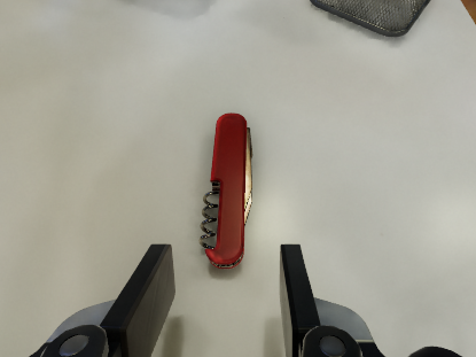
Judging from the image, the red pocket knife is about 89 millimetres long.
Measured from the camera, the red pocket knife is 179 millimetres away.
